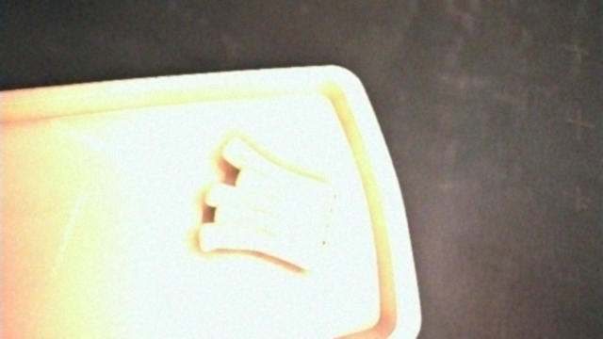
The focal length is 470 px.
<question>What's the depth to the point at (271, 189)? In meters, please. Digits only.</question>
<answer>0.220</answer>
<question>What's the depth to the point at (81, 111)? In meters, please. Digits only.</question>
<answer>0.221</answer>
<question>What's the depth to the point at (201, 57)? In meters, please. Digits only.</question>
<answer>0.247</answer>
